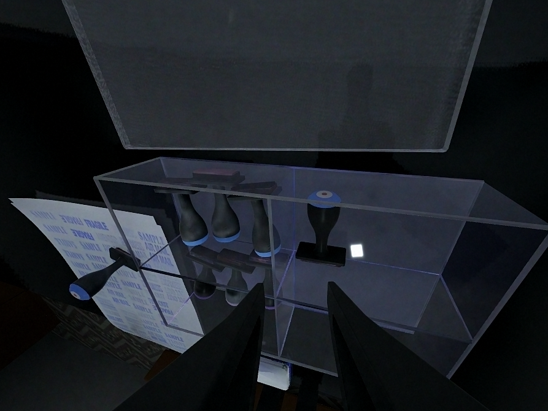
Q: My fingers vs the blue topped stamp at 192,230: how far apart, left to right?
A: Should be 88 mm to the left.
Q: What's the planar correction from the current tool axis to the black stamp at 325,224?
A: It needs 20 mm to the right and 15 mm up.
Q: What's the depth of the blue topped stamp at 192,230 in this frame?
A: The blue topped stamp at 192,230 sits about 182 mm away.
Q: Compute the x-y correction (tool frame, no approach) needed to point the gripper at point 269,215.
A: That's 14 mm to the left and 34 mm up.
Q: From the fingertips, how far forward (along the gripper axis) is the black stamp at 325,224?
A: Approx. 44 mm.
